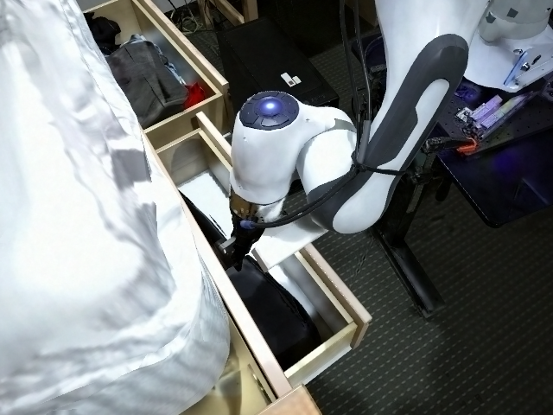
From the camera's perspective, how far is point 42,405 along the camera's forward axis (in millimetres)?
279

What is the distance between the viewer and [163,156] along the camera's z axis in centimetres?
96.9

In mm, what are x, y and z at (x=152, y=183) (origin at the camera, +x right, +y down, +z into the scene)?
(-115, -22, 372)

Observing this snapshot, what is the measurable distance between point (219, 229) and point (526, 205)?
0.665 meters

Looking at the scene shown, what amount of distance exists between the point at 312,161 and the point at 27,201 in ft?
1.010

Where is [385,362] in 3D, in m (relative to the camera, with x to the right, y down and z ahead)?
(0.363, 0.515, 1.339)

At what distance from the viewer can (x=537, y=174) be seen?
2.666ft

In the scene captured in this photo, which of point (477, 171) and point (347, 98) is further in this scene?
point (347, 98)

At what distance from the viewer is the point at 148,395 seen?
1.061 ft

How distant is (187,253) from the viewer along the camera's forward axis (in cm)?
34.7

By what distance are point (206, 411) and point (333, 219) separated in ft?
0.858

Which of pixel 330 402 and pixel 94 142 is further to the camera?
pixel 330 402

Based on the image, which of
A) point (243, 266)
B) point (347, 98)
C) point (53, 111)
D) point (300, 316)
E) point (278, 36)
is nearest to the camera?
point (53, 111)

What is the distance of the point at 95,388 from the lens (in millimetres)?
294

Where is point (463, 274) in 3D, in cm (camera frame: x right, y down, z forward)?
(68.9, 24.7, 148.5)

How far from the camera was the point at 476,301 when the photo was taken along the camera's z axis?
1.431 metres

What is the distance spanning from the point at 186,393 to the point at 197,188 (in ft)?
2.482

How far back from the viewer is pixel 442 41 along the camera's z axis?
1.196 ft

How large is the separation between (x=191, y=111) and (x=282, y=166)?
23.63 inches

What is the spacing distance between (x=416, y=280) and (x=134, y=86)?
109.0cm

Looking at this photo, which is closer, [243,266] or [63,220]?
[63,220]

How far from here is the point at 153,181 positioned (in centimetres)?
37.5

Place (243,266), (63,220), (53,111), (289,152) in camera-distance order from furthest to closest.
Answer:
1. (243,266)
2. (289,152)
3. (53,111)
4. (63,220)
